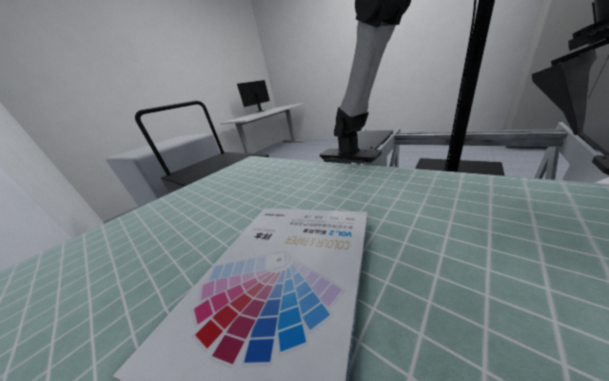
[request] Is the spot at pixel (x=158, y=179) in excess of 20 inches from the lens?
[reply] Yes.
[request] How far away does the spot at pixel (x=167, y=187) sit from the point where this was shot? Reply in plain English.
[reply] The camera is 43.1 inches from the spot at pixel (x=167, y=187).
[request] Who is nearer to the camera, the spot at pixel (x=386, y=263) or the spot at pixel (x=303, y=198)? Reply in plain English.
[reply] It looks like the spot at pixel (x=386, y=263) is nearer.
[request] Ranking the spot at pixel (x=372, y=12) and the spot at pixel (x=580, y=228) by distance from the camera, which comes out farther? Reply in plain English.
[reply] The spot at pixel (x=372, y=12), it's more distant.
